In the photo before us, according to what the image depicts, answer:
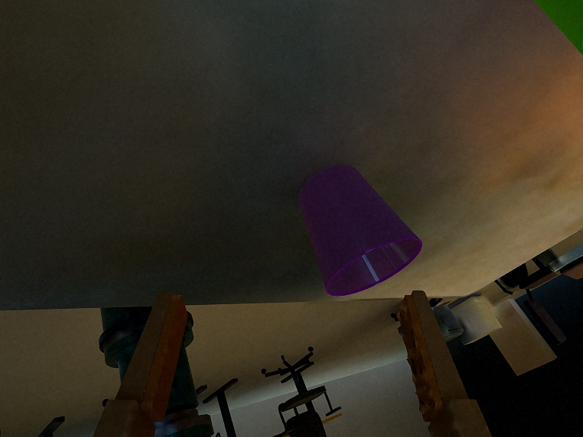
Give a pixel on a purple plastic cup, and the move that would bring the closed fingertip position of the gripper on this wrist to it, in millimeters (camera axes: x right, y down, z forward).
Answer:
(363, 253), offset (47, -6, 117)

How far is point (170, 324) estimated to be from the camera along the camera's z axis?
113mm

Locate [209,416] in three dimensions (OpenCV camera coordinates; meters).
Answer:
(-0.121, 0.290, 0.543)

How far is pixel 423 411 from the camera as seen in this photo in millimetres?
102

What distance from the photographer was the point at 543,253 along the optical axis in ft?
4.022

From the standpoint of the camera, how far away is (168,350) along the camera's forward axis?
4.28 inches

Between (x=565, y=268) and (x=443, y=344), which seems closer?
(x=443, y=344)

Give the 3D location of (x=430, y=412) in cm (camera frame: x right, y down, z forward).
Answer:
(3.7, 5.2, 9.9)

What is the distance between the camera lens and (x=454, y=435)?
3.51 inches

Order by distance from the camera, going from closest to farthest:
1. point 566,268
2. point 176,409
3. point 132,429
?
1. point 132,429
2. point 176,409
3. point 566,268

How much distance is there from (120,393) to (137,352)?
0.037ft

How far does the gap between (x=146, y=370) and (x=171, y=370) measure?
1.1 centimetres

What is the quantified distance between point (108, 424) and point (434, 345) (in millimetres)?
88

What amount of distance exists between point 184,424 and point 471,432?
0.501 meters

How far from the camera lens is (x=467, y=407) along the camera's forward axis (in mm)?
91

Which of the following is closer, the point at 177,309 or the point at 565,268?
the point at 177,309

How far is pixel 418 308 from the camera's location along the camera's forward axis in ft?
0.382

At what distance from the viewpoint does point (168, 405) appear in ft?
1.678
